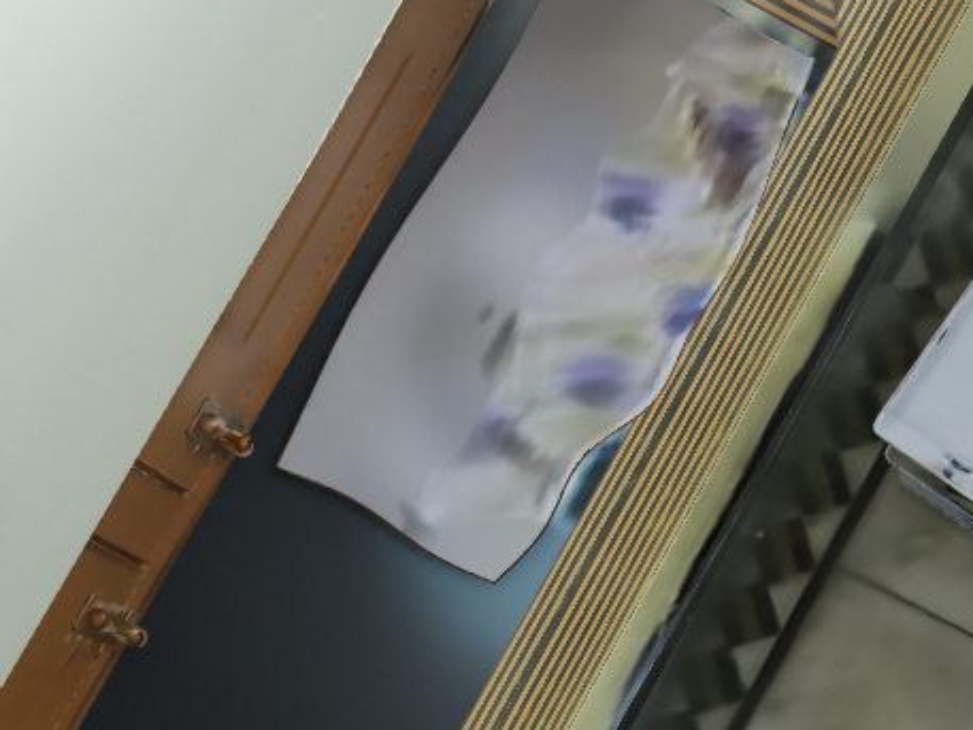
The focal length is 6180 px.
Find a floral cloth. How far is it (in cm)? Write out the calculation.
Location: (597, 230)
Edges: (400, 534), (711, 0)
Span in the image = sqrt((711 - 400)**2 + (534 - 0)**2) = 618 px
True span ~ 38.3 cm
Distance = focal length * true span / span in the image = 6180 * 38.3 / 618 = 383.0 cm
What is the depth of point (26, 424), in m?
2.323
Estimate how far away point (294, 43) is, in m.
2.417
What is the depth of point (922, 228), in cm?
456.0
